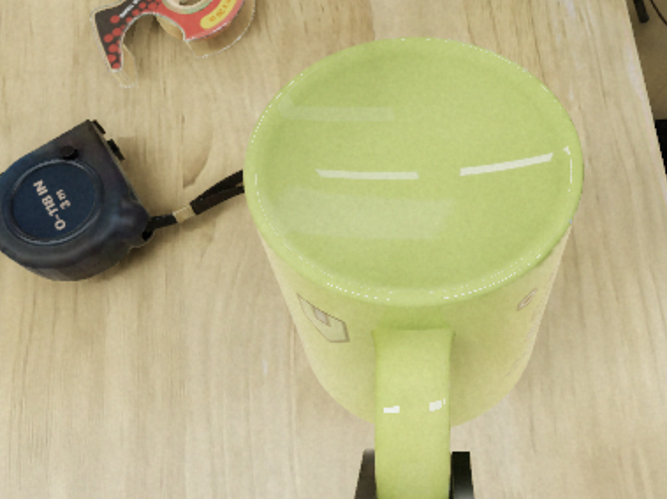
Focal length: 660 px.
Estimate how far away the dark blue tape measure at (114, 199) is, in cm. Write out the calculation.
Real span ≈ 6.3 cm
Edge pixels: (74, 128), (140, 245)
Apparent span = √((140 - 74)² + (245 - 128)²) = 134 px
Depth = focal length × real span / apparent span = 660 × 6.3 / 134 = 31.0 cm
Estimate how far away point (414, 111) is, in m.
0.175
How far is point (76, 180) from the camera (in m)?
0.296
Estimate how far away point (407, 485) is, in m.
0.149
